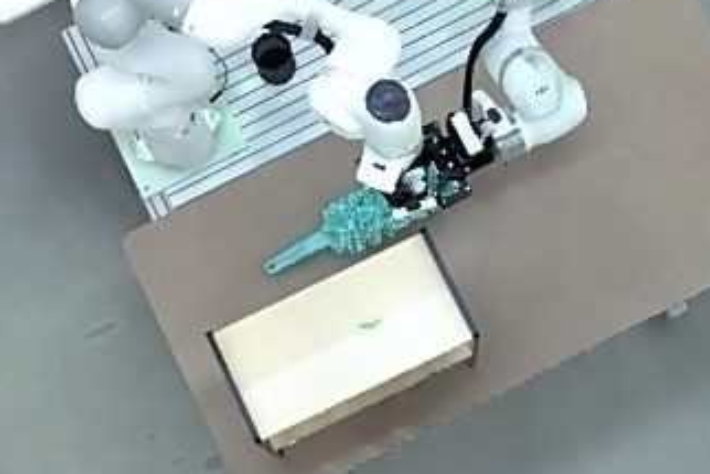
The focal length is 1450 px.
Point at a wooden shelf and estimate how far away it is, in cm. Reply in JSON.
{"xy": [303, 371], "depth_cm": 240.7}
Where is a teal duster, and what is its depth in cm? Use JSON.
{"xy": [340, 232], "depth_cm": 272.7}
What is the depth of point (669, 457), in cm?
352.7
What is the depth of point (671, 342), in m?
3.57
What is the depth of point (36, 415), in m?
3.66
